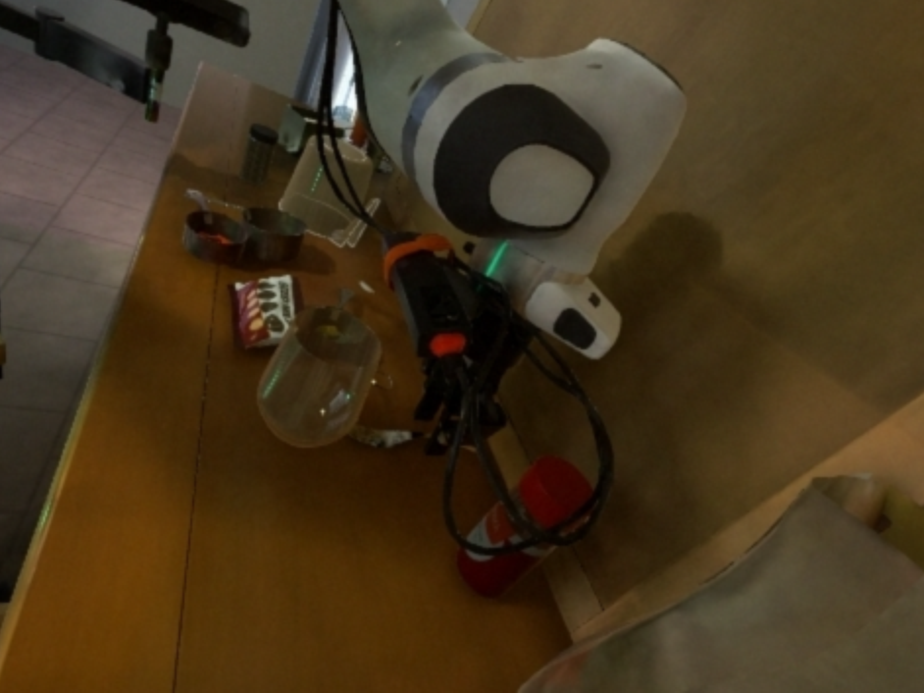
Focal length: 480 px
For the clear drinking glass, the width is eight centimetres.
The metal container at (212,222) sits sixty-one centimetres from the camera.
The longest visible dimension of the clear drinking glass is twelve centimetres.
